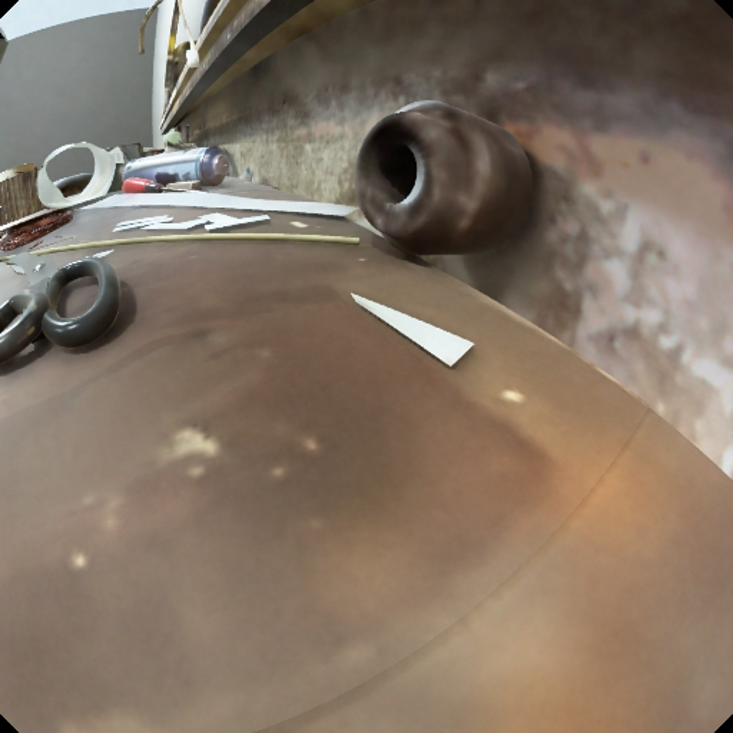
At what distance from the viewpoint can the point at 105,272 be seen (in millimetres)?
109

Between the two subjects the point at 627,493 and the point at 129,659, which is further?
the point at 627,493

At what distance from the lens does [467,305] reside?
0.14 m

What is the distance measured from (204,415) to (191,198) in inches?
14.61

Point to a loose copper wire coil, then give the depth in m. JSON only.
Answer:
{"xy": [27, 238], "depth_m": 0.235}

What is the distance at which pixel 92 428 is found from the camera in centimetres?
6.6

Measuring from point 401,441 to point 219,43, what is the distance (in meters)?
0.46

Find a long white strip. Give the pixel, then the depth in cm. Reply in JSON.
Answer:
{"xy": [214, 198], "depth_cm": 32.9}

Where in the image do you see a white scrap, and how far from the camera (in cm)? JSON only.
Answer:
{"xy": [451, 352], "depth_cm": 10.1}

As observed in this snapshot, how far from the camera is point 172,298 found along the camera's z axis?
12.5 cm

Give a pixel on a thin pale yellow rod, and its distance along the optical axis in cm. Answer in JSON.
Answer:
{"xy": [351, 241], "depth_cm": 18.9}

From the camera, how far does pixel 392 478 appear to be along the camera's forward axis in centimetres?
6.6

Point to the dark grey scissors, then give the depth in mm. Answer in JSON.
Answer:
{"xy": [100, 319], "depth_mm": 92}

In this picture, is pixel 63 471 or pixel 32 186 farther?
pixel 32 186

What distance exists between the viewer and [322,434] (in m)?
0.07

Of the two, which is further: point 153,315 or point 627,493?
point 153,315

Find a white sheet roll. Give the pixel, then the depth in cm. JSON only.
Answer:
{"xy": [98, 191], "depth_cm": 46.5}

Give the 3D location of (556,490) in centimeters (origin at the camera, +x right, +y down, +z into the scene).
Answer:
(4.1, 2.6, 6.4)

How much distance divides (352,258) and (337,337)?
80 mm

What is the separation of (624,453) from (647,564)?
3.4cm

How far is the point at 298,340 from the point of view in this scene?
0.10 meters

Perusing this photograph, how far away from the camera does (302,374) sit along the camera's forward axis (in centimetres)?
9.1

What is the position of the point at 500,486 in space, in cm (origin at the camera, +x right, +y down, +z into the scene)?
(2.7, 2.4, 6.5)
